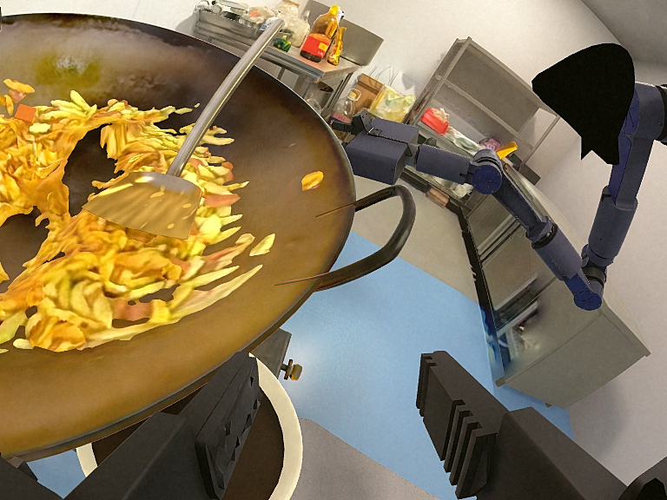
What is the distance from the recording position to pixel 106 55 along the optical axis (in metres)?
0.364

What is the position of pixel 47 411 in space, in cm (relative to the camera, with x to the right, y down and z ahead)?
(-10.8, 6.1, 7.1)

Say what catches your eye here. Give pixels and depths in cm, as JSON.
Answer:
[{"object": "long handled wok spatula", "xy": [169, 201], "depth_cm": 28.0}]

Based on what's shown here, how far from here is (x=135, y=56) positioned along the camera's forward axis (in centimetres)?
39.4

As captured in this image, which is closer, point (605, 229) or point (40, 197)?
point (40, 197)

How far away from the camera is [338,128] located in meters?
0.563

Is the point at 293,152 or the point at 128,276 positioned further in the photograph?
the point at 293,152

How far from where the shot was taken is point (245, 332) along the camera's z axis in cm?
12.7

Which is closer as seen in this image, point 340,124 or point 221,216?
point 221,216

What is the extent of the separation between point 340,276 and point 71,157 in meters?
0.455

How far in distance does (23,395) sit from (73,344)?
0.068 metres

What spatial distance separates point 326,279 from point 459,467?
11.7 centimetres

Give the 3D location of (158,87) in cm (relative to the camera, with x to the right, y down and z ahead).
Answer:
(-29.3, -27.3, 41.7)

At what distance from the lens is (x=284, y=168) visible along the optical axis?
344 millimetres

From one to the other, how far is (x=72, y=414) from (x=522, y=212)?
1.955ft

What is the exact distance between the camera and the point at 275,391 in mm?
245

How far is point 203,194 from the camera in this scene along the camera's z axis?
0.338 metres

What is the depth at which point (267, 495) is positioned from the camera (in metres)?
0.186
